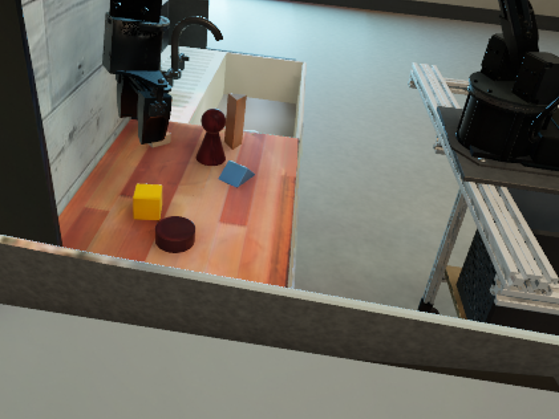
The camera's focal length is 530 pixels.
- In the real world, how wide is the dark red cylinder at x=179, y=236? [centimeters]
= 3.9
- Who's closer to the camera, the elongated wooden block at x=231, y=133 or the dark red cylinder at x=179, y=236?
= dark red cylinder
